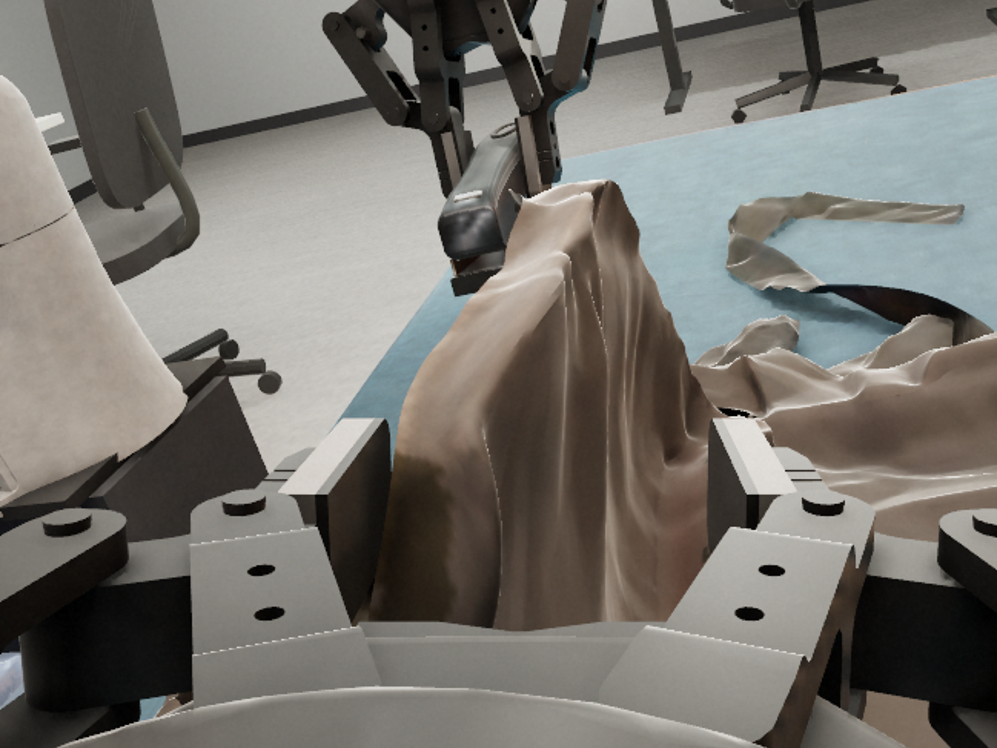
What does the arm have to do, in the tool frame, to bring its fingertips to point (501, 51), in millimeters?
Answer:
Left: 31 mm, up: 87 mm and forward: 296 mm.
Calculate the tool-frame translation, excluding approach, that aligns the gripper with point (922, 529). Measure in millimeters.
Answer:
Right: 123 mm and down: 83 mm.
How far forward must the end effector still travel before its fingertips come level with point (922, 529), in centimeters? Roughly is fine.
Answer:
18 cm.
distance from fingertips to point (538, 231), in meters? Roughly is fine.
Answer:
0.08 m.
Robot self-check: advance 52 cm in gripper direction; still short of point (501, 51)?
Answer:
No.
